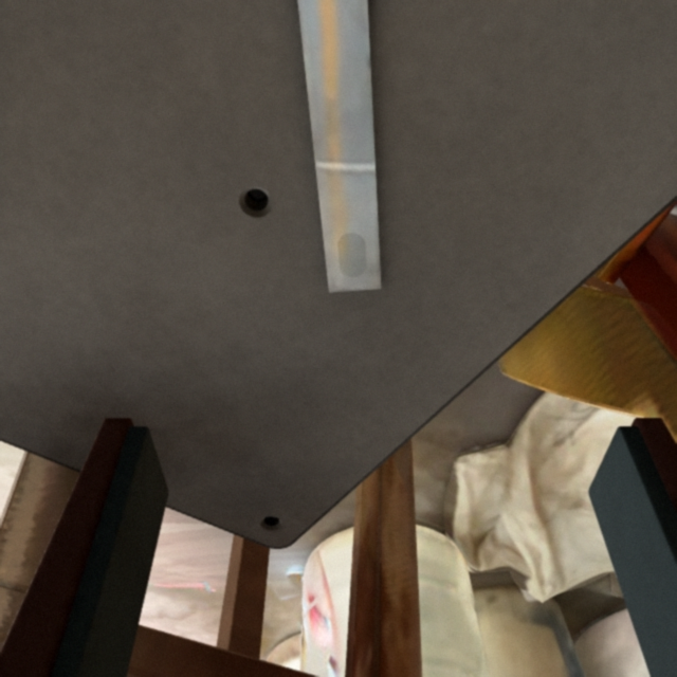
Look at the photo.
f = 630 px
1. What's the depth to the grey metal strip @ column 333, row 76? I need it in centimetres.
20.9 cm
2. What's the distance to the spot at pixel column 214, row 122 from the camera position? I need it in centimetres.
22.1 cm
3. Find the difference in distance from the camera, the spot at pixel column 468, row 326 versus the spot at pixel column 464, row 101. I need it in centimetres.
5.8 cm
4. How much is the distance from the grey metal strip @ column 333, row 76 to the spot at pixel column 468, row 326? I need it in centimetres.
12.0 cm
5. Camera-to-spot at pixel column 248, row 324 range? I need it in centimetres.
27.4 cm
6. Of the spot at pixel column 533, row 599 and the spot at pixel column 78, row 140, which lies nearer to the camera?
the spot at pixel column 78, row 140
